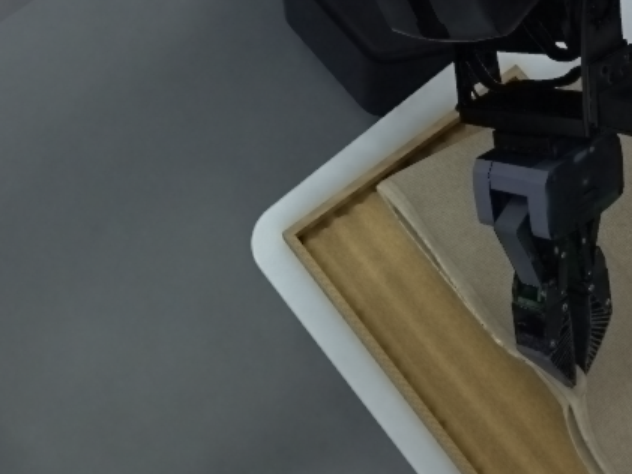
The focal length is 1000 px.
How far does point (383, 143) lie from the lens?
0.914 m

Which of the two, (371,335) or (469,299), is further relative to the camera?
(371,335)

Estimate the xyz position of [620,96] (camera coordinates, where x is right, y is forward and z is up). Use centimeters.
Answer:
(16.6, 55.5, 7.7)

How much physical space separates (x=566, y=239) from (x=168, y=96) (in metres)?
1.233

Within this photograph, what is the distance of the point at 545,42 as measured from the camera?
0.558 metres

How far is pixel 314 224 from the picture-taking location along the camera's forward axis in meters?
0.883

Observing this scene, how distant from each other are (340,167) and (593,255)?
11.93 inches

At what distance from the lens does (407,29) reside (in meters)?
0.555

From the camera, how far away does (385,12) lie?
563mm

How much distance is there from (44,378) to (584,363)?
115.8cm

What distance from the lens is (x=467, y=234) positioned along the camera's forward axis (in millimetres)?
764

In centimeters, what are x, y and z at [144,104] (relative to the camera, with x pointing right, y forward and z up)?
(-30.6, 176.6, 23.8)

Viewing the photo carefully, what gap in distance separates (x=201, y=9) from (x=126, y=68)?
0.575ft

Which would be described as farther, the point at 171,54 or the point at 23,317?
the point at 171,54

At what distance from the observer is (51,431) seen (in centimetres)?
162.4

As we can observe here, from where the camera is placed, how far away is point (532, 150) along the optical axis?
605 mm

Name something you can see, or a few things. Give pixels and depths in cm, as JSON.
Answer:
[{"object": "wooden tray wall", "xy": [349, 318], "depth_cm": 84.8}]

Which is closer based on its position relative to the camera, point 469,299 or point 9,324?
point 469,299
